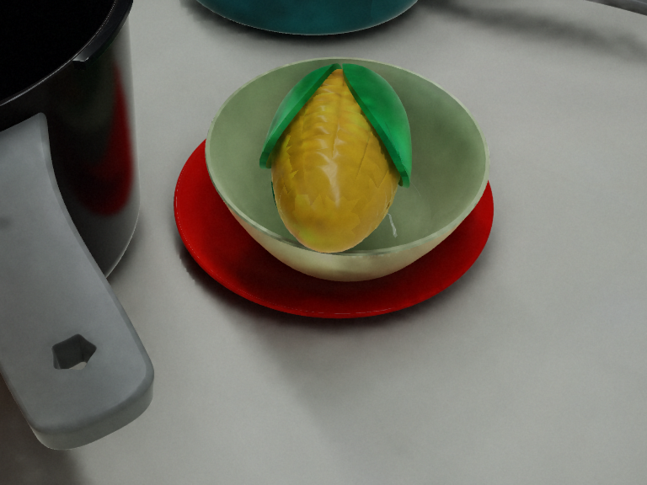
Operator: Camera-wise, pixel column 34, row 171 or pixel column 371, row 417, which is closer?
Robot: Pixel column 34, row 171.
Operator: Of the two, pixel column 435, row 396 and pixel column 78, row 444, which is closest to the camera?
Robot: Pixel column 78, row 444.
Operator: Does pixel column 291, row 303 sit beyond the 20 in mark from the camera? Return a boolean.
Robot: False
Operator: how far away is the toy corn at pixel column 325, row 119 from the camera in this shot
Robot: Approx. 9 in.
